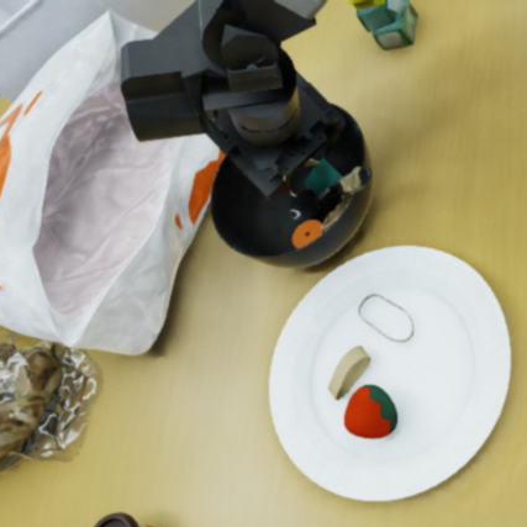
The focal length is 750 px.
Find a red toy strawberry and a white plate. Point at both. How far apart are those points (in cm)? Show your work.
Red toy strawberry: pixel (372, 414), depth ≈ 59.9 cm
White plate: pixel (456, 333), depth ≈ 64.3 cm
Offset in the image plane ≈ 9.4 cm
Depth offset = 64.3 − 59.9 = 4.4 cm
Total distance = √(offset in the image plane² + depth offset²) = √(9.4² + 4.4²) = 10.4 cm
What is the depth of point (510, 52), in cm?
74.5
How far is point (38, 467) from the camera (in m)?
0.785
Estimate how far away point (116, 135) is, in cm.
95.0
